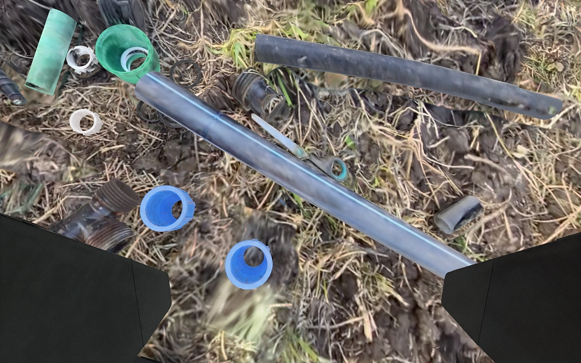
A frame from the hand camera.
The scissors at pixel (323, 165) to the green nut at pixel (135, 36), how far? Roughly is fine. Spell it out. thirty-two centimetres
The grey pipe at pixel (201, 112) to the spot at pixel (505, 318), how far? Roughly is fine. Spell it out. twenty centimetres
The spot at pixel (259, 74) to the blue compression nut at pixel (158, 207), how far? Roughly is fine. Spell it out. twenty-two centimetres
